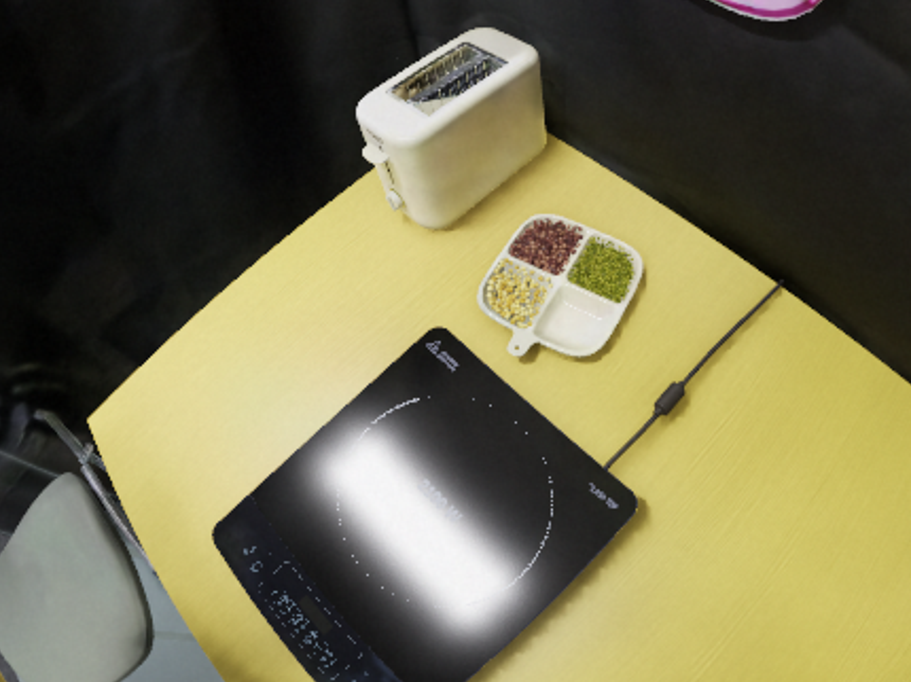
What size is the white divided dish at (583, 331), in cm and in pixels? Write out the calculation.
Actual size ≈ 16.6 cm
Opposite edges: (495, 258), (616, 324)
Size in the image = sqrt((616 - 495)^2 + (324 - 258)^2) = 138 px
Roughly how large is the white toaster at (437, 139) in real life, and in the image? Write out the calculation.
Actual size ≈ 24.3 cm
Opposite edges: (379, 177), (539, 74)
Size in the image = sqrt((539 - 379)^2 + (177 - 74)^2) = 190 px
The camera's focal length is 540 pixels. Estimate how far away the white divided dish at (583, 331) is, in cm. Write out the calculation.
Distance = focal length * actual size / size in the image = 540 * 16.6 / 138 = 65.0 cm
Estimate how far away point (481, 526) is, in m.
0.460
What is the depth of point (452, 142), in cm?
61.3
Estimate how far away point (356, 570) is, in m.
0.440
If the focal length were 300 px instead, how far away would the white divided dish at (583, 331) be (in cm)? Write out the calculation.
Distance = focal length * actual size / size in the image = 300 * 16.6 / 138 = 36.1 cm
